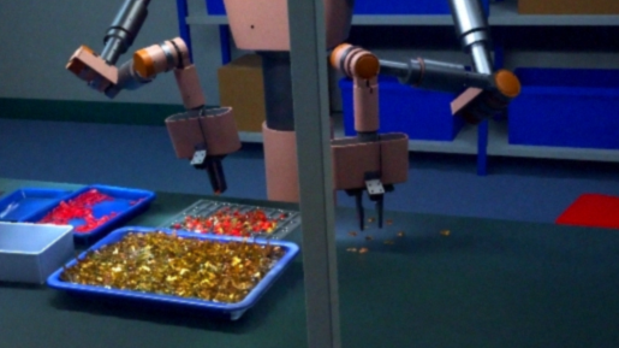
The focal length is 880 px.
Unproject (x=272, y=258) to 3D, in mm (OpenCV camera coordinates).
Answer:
(-64, 145, 1517)

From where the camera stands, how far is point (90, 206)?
187.1 cm

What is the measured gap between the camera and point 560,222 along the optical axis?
2.42 meters

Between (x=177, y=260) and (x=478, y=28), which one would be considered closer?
(x=177, y=260)

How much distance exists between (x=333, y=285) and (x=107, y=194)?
1.05 metres

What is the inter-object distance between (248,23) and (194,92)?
0.36 m

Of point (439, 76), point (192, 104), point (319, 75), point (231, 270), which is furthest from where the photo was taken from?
point (192, 104)

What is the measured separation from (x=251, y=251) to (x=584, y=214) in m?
1.26

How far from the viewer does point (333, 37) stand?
201.7 centimetres

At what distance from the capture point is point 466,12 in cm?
177.7

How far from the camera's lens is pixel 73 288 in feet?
4.72

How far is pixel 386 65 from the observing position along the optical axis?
158.3cm

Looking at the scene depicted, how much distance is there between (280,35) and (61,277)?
2.642ft

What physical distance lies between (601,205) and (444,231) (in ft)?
3.40

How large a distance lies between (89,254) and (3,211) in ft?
1.43

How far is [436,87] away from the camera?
1626 mm

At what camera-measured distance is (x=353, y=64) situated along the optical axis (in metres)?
1.53

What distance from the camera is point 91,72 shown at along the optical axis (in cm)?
194.3

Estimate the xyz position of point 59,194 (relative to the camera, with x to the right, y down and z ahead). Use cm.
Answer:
(-55.4, 4.5, 194.8)

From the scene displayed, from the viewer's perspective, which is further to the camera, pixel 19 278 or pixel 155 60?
pixel 155 60

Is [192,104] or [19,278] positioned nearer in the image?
[19,278]

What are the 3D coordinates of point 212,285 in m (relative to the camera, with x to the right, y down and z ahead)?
(-0.157, 0.180, 1.419)

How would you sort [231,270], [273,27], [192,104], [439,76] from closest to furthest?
[231,270] → [439,76] → [192,104] → [273,27]
